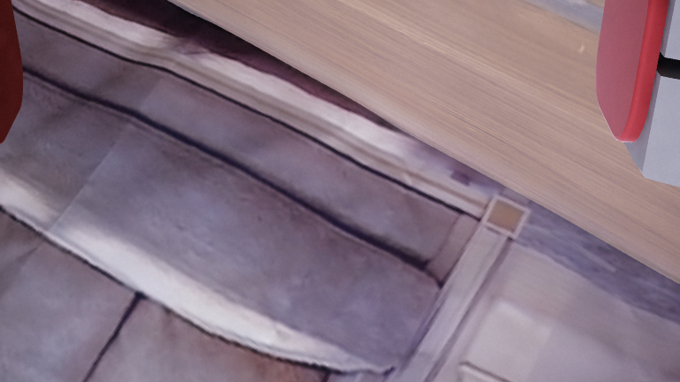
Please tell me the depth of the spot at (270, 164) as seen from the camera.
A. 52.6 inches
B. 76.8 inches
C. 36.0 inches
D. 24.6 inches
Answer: D
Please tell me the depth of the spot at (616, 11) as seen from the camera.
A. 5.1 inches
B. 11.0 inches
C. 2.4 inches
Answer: A
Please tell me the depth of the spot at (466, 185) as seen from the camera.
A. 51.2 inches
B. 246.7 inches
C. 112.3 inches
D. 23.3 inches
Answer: D
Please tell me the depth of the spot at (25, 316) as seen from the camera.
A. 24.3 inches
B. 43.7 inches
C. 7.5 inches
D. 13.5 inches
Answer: A
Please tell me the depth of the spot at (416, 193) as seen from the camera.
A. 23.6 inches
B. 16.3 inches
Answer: A
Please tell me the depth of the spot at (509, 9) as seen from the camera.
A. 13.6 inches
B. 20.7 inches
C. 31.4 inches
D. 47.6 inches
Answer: A
